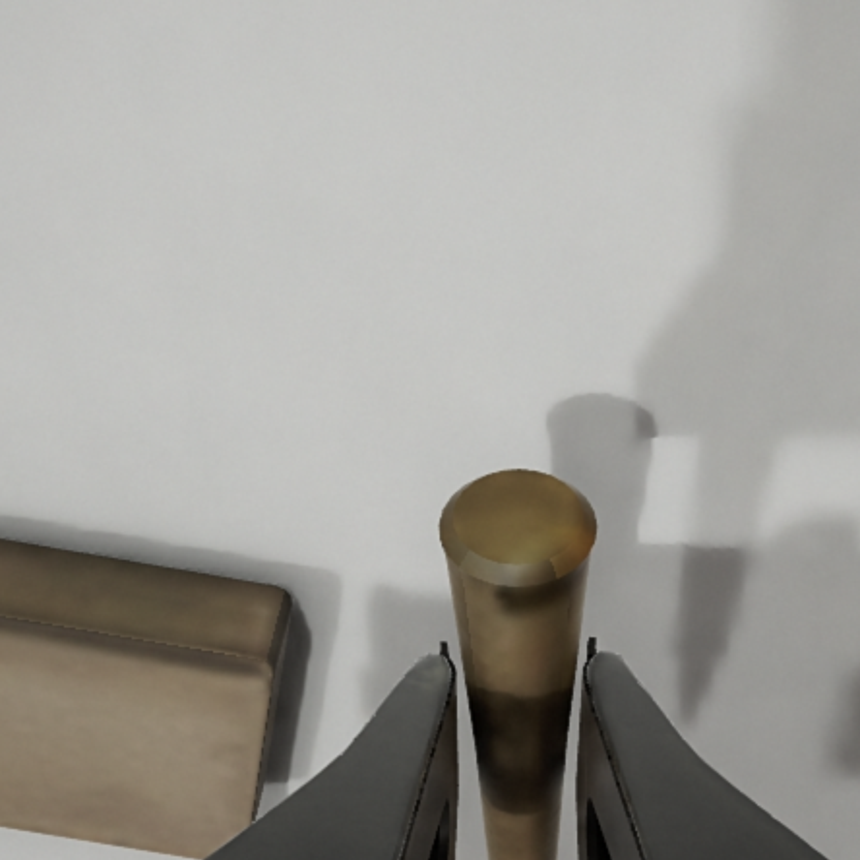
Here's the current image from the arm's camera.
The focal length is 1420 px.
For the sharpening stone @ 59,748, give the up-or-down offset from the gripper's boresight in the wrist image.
Down: 0.045 m
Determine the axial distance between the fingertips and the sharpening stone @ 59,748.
0.043 m
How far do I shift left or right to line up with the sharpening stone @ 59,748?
Left: 0.073 m
